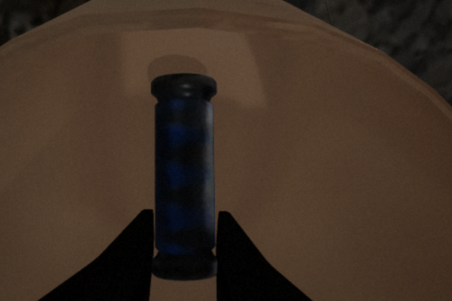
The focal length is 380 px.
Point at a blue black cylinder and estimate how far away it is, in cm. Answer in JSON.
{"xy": [174, 215], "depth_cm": 10.5}
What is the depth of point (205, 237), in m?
0.106
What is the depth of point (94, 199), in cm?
14.3
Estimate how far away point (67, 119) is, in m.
0.110
